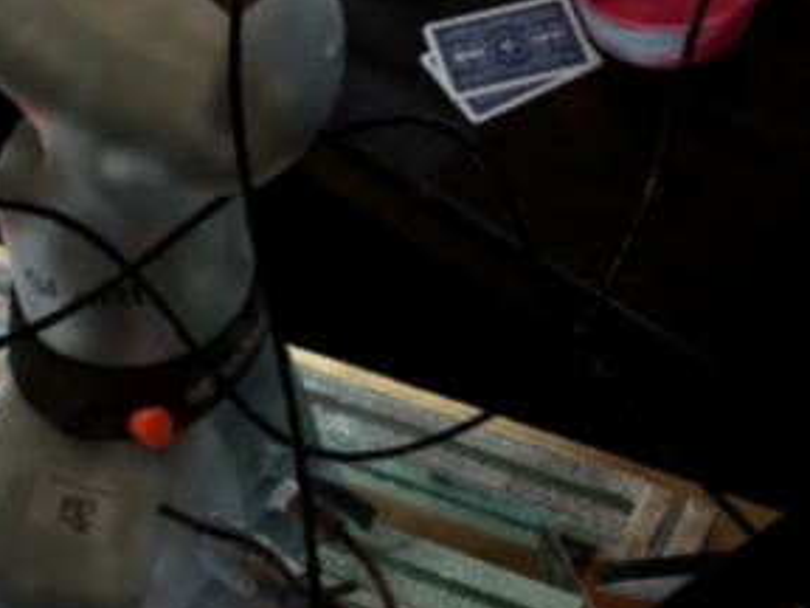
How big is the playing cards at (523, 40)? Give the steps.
Real size ~ 9.4 cm
Opposite edges: (438, 81), (576, 16)
Size in the image = sqrt((576 - 438)**2 + (81 - 16)**2) = 153 px
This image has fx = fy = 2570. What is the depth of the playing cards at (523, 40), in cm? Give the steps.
Distance from the camera = focal length * real size / size in the image = 2570 * 9.4 / 153 = 157.9 cm
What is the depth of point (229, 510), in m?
1.216
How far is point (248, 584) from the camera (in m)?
1.185
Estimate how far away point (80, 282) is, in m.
1.112
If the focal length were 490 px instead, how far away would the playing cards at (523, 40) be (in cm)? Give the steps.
Distance from the camera = focal length * real size / size in the image = 490 * 9.4 / 153 = 30.1 cm
